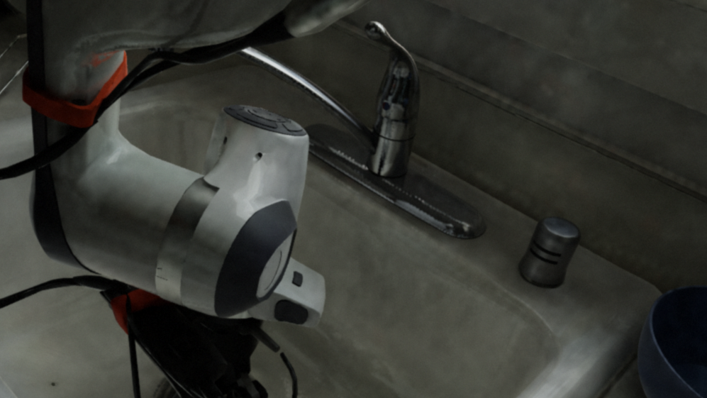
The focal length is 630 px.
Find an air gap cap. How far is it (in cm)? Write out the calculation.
Position in the image: (546, 236)
Edges: (534, 285), (566, 219)
Span in pixels = sqrt((566 - 534)^2 + (285 - 219)^2) = 73 px
Real span: about 6.7 cm
Distance = focal length * real span / span in pixels = 630 * 6.7 / 73 = 57.8 cm
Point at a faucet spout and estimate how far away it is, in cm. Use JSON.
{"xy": [280, 67], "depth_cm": 59.0}
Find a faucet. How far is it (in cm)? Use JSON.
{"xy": [398, 91], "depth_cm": 61.4}
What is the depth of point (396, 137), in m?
0.648
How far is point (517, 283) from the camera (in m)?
0.596
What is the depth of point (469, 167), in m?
0.751
